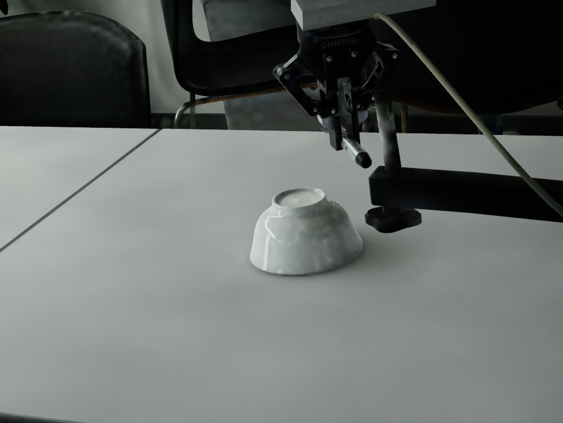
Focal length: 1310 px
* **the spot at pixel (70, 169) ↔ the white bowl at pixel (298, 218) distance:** 0.5 meters
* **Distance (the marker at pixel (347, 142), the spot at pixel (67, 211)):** 0.5 meters
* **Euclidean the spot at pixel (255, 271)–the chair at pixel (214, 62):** 1.9 meters
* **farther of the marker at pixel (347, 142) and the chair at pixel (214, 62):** The chair
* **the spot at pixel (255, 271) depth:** 1.4 meters
